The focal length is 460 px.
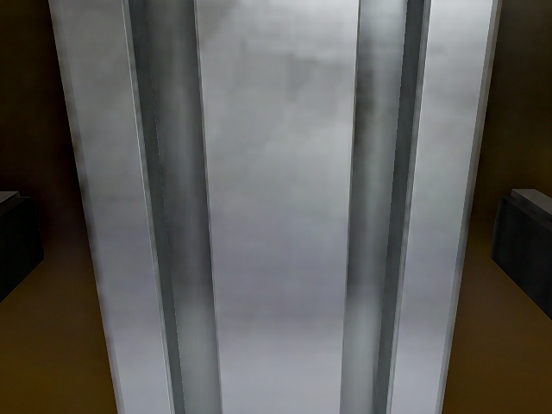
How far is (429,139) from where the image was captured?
0.215 feet

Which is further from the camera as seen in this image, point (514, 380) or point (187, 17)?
point (514, 380)

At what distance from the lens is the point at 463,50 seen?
6.1cm

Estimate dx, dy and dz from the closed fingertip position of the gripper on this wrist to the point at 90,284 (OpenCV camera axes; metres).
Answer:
(-0.041, 0.014, 0.022)

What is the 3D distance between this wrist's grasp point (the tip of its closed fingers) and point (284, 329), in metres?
0.019

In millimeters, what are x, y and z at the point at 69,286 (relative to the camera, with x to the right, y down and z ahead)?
(-48, 18, 106)

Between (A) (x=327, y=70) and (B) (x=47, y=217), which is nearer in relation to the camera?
(A) (x=327, y=70)

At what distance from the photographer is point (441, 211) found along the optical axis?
6.9cm

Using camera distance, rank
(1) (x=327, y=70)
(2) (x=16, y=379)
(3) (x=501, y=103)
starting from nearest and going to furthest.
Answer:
(1) (x=327, y=70) < (3) (x=501, y=103) < (2) (x=16, y=379)

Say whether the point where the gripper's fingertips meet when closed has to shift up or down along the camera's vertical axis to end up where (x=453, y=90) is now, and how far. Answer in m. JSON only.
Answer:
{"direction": "up", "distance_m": 0.020}

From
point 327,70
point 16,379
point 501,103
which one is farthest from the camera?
point 16,379

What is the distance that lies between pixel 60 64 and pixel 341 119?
0.126ft

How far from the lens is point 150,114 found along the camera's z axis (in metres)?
0.072

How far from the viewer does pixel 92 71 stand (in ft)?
0.201

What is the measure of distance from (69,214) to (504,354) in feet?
0.358

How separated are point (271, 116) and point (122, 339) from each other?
0.145ft

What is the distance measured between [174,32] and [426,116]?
0.126ft

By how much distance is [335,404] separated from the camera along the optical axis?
8.2cm

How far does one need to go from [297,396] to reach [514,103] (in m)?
0.071

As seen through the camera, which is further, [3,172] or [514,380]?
[514,380]

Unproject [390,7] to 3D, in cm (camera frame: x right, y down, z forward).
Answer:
(1.7, -2.9, 6.7)

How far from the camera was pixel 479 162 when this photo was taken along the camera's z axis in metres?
0.098

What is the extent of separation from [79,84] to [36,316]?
0.070 metres

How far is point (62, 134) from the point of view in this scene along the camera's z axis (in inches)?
3.69

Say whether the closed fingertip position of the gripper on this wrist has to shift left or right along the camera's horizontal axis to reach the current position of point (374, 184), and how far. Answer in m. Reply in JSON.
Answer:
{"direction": "right", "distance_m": 0.018}

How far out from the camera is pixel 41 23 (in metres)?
0.086

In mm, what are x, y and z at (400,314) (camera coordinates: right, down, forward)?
(20, 18, 76)
